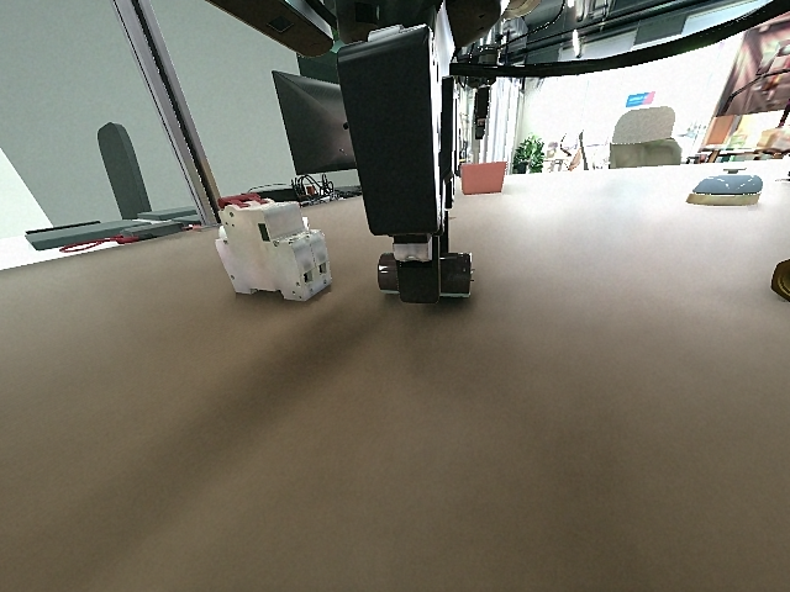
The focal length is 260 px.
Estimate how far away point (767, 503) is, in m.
0.064
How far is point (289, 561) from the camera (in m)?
0.062
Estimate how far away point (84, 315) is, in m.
0.201
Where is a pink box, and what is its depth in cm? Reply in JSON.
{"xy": [484, 172], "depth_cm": 64.1}
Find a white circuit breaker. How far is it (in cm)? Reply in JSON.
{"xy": [267, 238], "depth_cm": 17.5}
